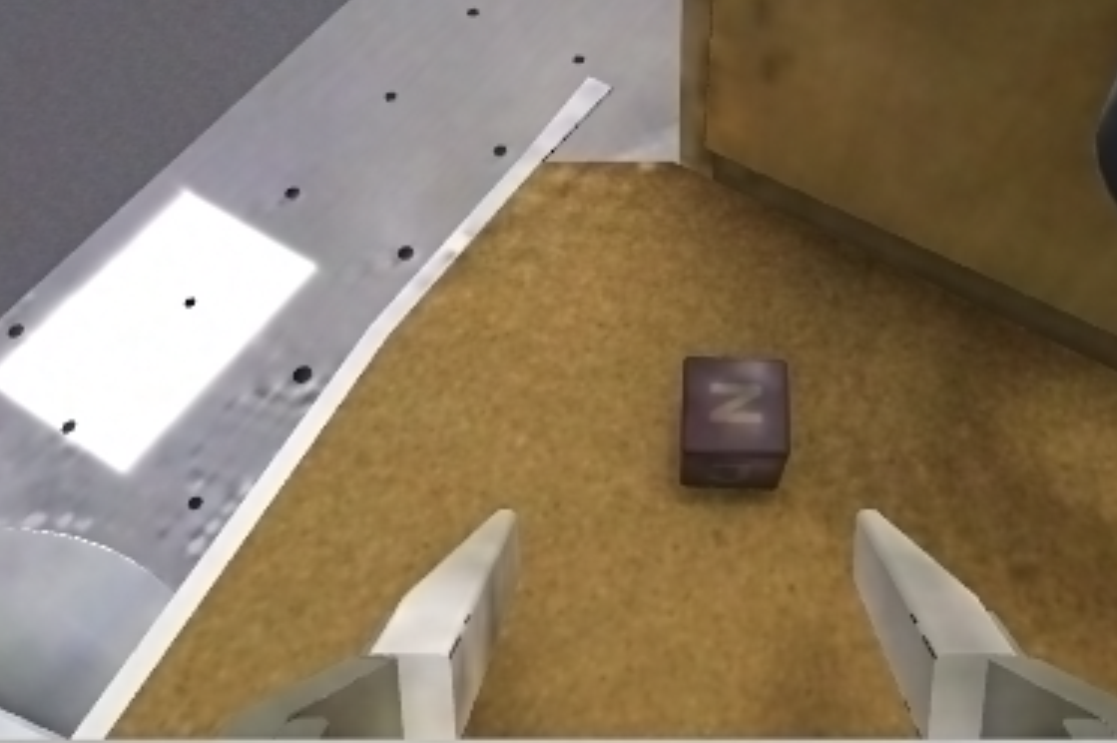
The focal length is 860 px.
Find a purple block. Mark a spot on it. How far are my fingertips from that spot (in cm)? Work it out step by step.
Where the fingertips would meet: pixel (686, 545), depth ≈ 19.6 cm
Purple block: pixel (747, 420), depth ≈ 25.0 cm
Forward = object depth - fingertip depth = 25.0 - 19.6 = 5.4 cm
Right of the fingertips ≈ 1.8 cm
Down from the fingertips ≈ -2.5 cm
Distance = √(forward² + right² + down²) = √(5.4² + 1.8² + (-2.5)²) = 6.2 cm
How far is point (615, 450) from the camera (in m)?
0.280
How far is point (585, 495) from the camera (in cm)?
27.3
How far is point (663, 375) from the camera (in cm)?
29.2
